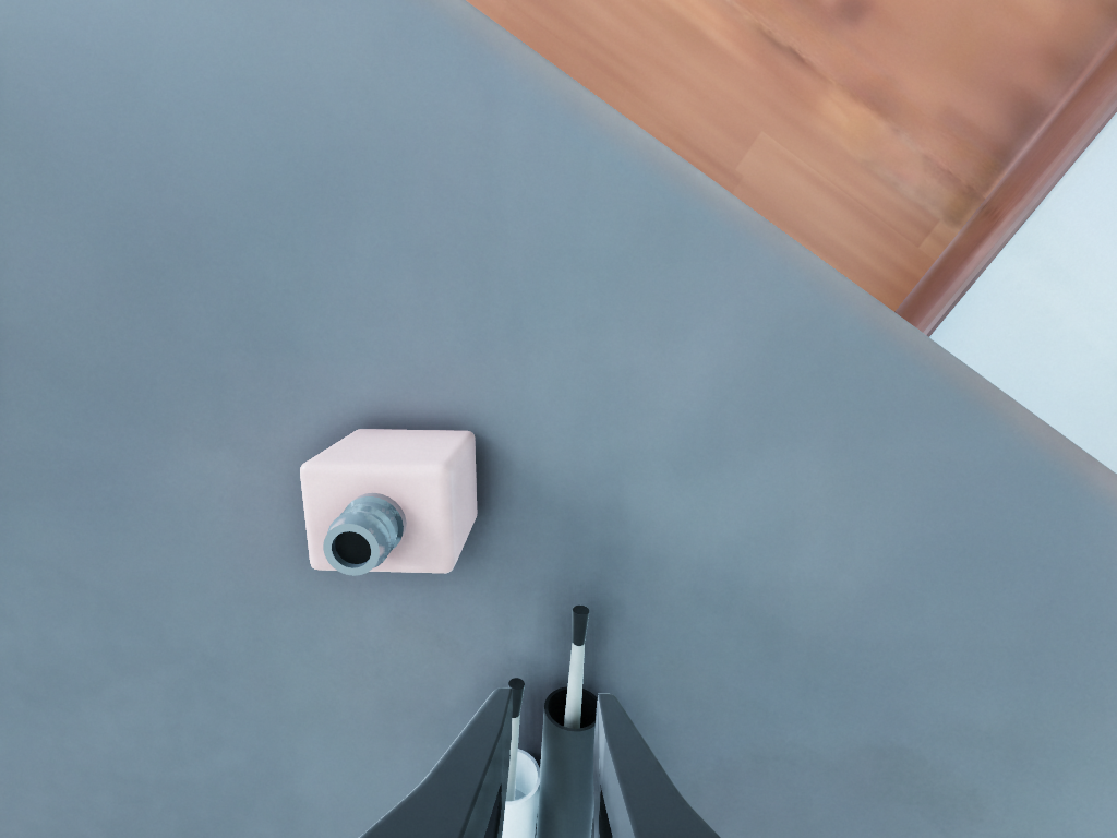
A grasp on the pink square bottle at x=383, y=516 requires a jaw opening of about 40 millimetres.
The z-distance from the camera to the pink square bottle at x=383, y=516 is 105 millimetres.
